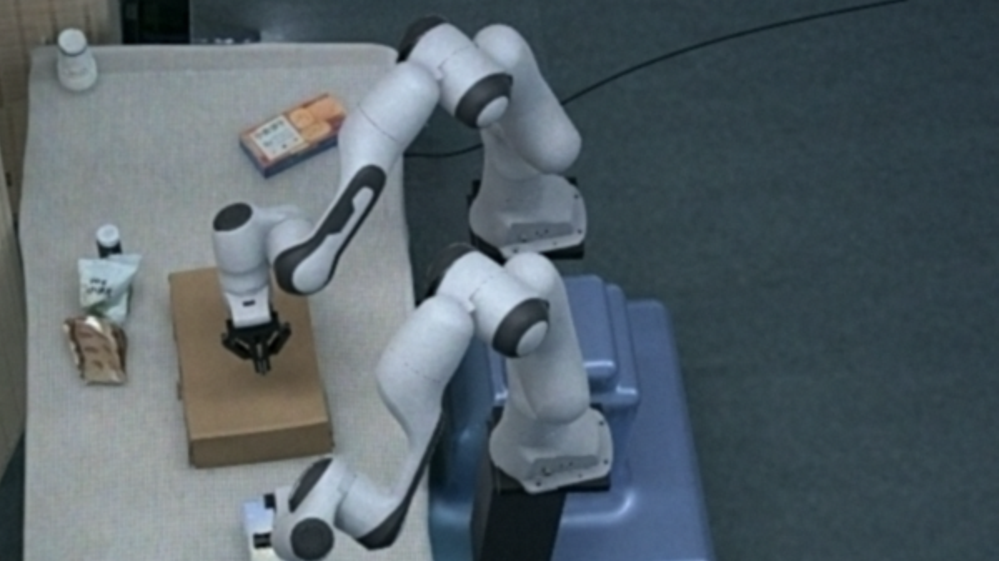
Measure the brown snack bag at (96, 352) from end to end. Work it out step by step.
Physical span ~ 12.0 cm
Endpoints: (96, 317), (96, 382)
Apparent span = 382 - 317 = 65 px
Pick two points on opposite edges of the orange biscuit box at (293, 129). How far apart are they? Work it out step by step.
Physical span ~ 10.4 cm
Endpoints: (285, 111), (307, 159)
Apparent span = sqrt((307 - 285)**2 + (159 - 111)**2) = 53 px
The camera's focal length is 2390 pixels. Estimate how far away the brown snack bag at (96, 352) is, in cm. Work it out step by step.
Depth = focal length * physical span / apparent span = 2390 * 12.0 / 65 = 441.2 cm
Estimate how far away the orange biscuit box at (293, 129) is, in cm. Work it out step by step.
Depth = focal length * physical span / apparent span = 2390 * 10.4 / 53 = 469.0 cm
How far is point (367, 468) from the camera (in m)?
4.364
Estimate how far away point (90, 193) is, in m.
4.608
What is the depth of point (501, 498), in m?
4.395
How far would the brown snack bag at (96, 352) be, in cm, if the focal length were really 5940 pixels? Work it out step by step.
Depth = focal length * physical span / apparent span = 5940 * 12.0 / 65 = 1096.6 cm
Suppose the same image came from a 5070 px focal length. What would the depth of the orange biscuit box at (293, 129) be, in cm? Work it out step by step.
Depth = focal length * physical span / apparent span = 5070 * 10.4 / 53 = 994.9 cm
